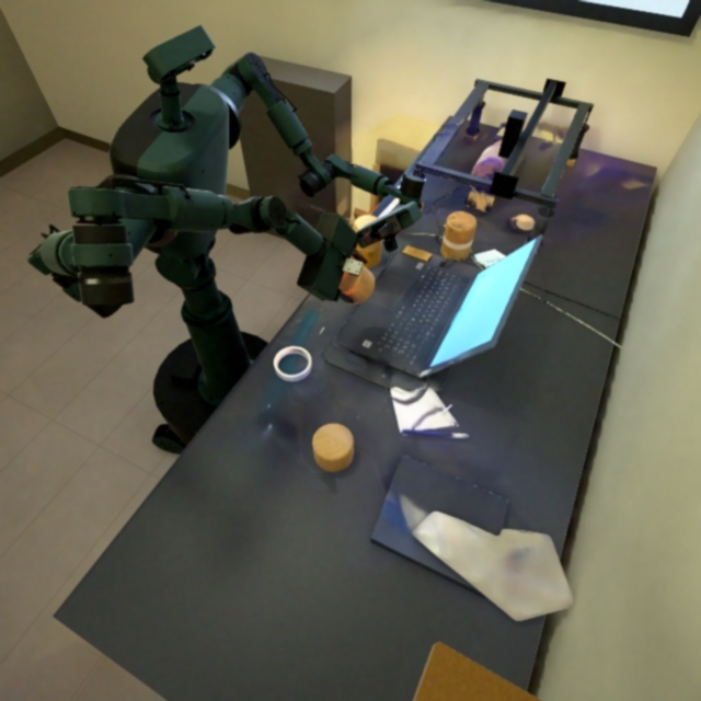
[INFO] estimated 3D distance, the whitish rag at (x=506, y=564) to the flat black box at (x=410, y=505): 21 centimeters
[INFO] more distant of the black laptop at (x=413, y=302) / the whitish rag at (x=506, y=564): The black laptop
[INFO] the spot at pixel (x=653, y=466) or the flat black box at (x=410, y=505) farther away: The flat black box at (x=410, y=505)
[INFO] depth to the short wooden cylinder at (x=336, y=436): 103 centimeters
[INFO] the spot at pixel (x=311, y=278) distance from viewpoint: 91 centimeters
